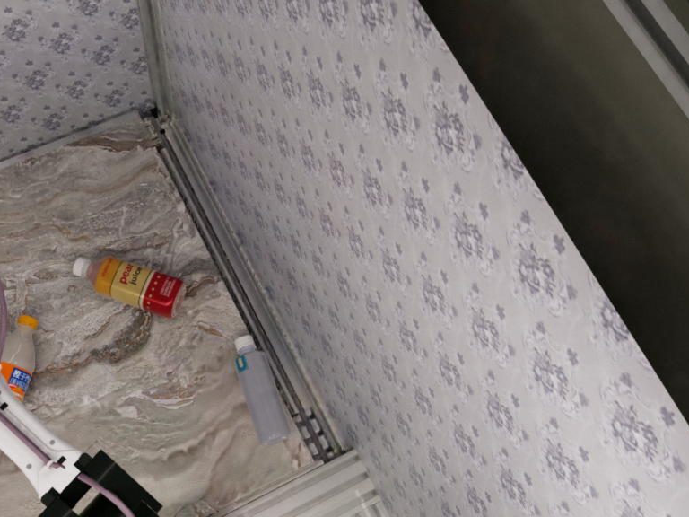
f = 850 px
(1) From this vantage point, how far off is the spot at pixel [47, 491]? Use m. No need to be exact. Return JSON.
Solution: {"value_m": 0.9}
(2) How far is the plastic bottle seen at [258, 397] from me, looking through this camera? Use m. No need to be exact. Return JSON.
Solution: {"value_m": 1.3}
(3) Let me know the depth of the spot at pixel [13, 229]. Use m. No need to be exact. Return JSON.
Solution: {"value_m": 1.4}
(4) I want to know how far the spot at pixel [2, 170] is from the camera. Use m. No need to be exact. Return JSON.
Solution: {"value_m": 1.5}
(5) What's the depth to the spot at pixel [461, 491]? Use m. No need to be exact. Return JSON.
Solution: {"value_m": 0.9}
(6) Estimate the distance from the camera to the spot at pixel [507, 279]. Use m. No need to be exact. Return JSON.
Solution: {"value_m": 0.6}
